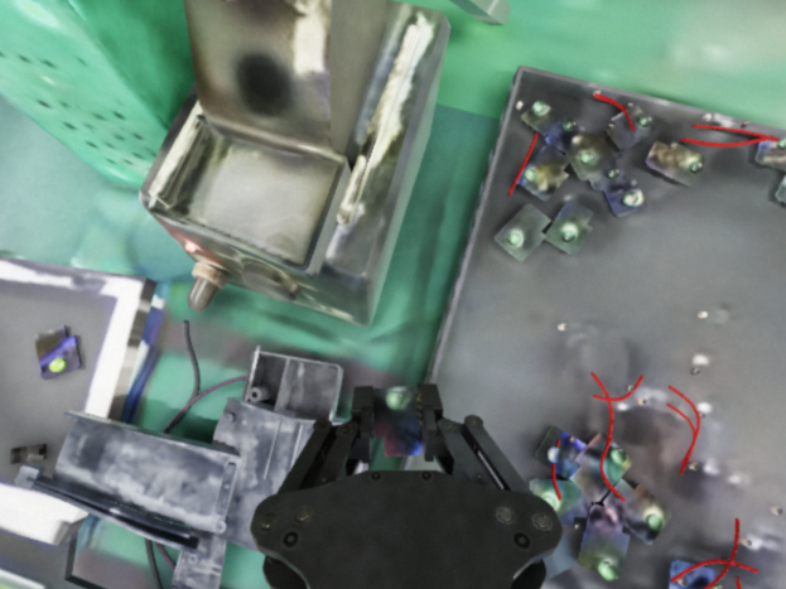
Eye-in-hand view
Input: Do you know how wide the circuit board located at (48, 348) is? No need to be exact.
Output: Roughly 3 cm.
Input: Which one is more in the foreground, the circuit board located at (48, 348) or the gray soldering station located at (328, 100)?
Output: The gray soldering station.
